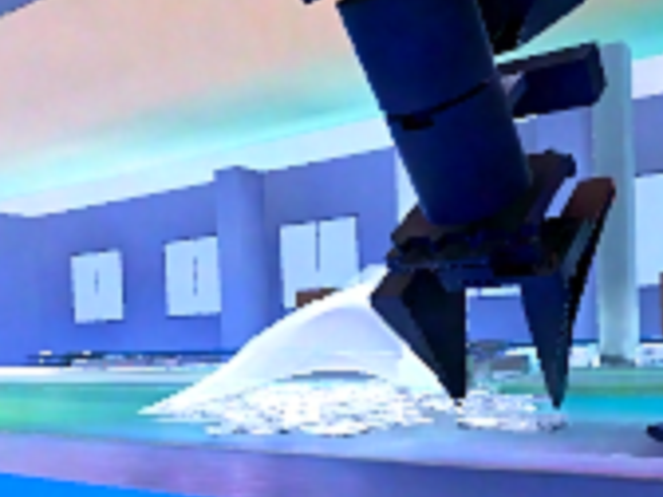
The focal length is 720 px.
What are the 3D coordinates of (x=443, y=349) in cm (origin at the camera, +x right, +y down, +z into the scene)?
(6.5, 5.5, 37.8)

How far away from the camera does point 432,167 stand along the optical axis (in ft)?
1.088

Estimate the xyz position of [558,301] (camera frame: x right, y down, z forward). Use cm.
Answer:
(10.5, 2.4, 30.7)

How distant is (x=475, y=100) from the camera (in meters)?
0.317

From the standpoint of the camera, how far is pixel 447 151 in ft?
1.064

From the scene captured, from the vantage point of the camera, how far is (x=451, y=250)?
335mm

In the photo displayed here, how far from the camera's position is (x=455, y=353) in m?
0.386

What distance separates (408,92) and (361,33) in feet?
0.096

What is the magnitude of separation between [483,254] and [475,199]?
29 mm

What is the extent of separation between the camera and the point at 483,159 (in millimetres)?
325

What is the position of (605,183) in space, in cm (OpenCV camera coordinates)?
(14.8, -3.4, 36.3)

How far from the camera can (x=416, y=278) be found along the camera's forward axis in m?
0.371

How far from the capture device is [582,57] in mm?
372

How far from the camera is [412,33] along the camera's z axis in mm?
305
